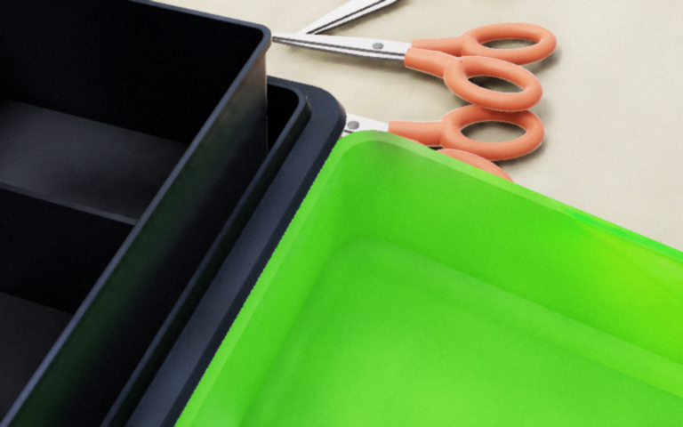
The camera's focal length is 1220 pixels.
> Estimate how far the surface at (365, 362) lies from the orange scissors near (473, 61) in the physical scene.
Around 0.147 m, point to point.
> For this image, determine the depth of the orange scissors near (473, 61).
Approximately 0.399 m.
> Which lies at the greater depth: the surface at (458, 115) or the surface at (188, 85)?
The surface at (458, 115) lies farther out.
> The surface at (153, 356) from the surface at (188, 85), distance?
I'd say 0.078 m.
